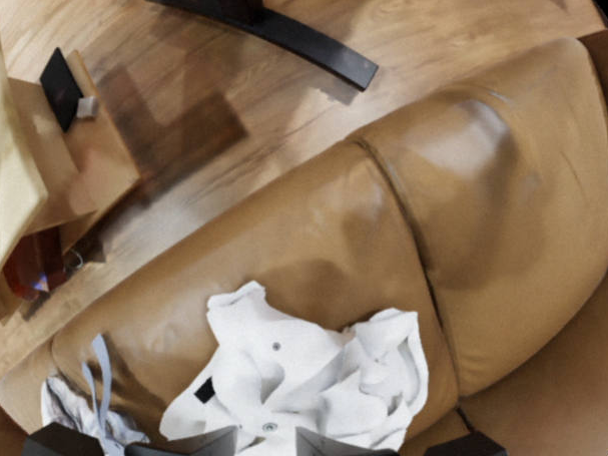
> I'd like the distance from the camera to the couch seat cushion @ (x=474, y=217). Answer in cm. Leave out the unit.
26.4
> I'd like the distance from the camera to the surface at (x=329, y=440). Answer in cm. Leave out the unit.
9.8
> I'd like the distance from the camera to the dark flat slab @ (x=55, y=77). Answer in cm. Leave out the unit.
43.9
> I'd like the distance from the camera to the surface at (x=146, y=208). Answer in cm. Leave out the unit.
67.9
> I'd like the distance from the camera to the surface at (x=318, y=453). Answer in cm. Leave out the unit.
8.4
